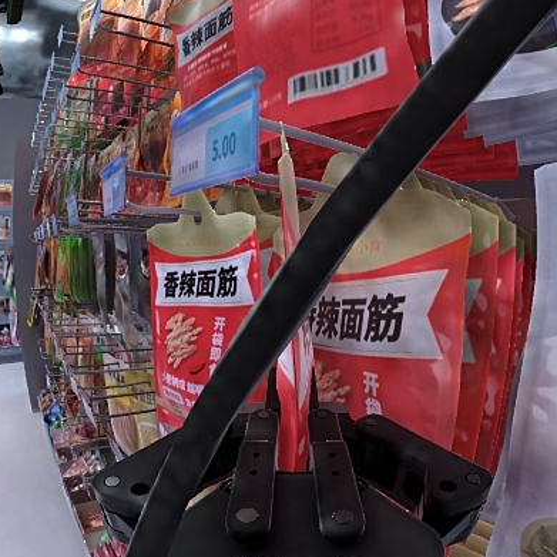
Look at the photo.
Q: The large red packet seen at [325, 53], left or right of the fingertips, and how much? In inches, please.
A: 0.9 to the right
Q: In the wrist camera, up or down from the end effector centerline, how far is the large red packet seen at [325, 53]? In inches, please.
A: 7.2 up
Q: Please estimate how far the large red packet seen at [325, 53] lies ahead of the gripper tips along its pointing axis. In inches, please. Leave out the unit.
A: 3.6
